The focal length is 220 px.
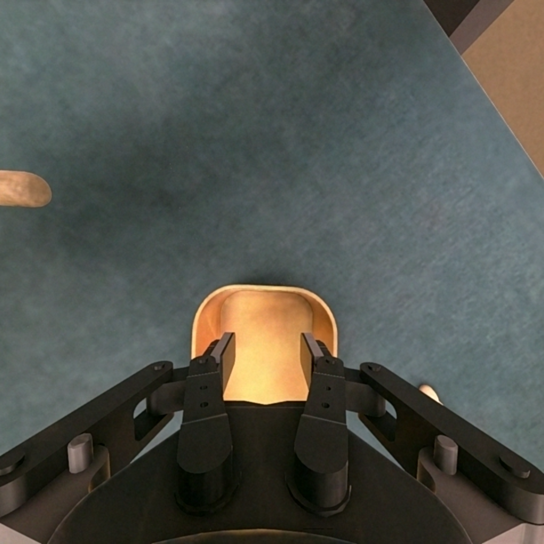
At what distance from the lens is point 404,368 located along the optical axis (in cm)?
23.4

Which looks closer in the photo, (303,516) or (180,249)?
(303,516)

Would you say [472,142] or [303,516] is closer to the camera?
[303,516]

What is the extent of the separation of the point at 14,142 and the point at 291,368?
354mm

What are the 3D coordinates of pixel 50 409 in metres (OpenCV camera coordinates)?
(-0.241, 0.150, 0.236)

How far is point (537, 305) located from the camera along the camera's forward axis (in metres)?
0.228

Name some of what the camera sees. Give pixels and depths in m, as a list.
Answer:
- drumstick (37, 193): 0.099 m

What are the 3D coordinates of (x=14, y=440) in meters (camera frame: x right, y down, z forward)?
(-0.284, 0.185, 0.239)

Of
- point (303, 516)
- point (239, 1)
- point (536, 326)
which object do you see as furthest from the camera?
point (536, 326)

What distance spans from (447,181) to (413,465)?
0.246 m

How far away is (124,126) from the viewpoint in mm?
210

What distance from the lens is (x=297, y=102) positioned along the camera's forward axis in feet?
0.686

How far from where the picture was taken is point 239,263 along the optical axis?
22.3 cm

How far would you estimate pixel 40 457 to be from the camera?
0.055m

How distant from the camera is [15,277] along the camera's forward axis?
22.3 cm

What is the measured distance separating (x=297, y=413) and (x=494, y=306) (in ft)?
0.898

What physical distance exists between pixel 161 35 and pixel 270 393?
0.364 m

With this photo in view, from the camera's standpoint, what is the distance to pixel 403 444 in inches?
3.02
